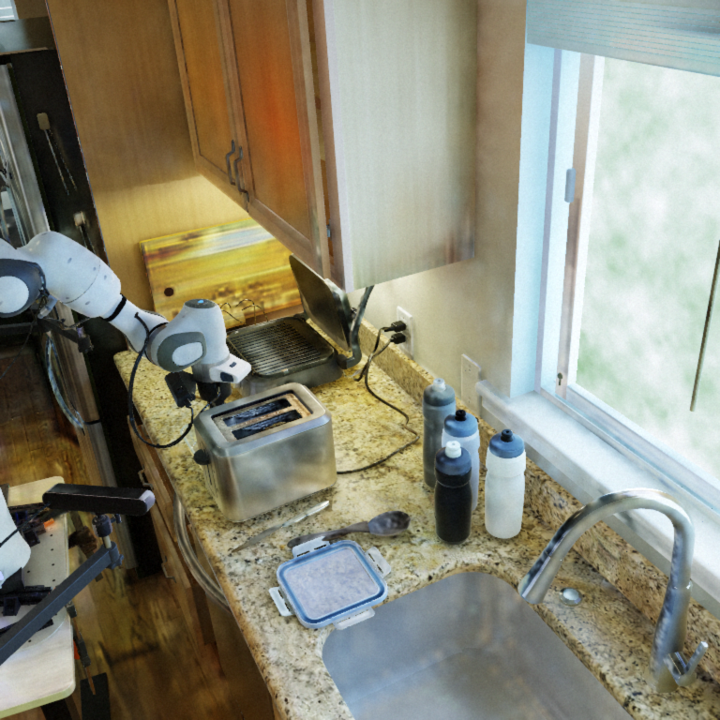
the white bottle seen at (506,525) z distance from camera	1.55 m.
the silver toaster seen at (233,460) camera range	1.56 m.
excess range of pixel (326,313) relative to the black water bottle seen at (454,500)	0.62 m.
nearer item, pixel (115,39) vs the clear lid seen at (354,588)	The clear lid seen at (354,588).
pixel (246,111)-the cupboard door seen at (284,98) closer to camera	The cupboard door seen at (284,98).
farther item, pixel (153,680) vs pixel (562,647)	Pixel (153,680).
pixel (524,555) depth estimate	1.53 m.
